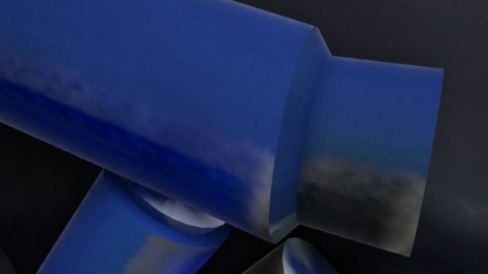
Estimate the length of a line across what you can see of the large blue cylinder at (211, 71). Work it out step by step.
True size ≈ 7.2 cm
Edge pixels: (171, 198), (234, 0)
Apparent size = sqrt((234 - 171)^2 + (198 - 0)^2) = 208 px
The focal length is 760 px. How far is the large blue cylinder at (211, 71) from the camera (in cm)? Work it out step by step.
Depth = focal length * true size / apparent size = 760 * 7.2 / 208 = 26.3 cm
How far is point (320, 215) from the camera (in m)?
0.257
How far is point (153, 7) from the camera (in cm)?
25.4
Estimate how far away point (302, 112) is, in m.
0.247
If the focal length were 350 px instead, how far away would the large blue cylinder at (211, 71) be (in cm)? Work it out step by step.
Depth = focal length * true size / apparent size = 350 * 7.2 / 208 = 12.1 cm
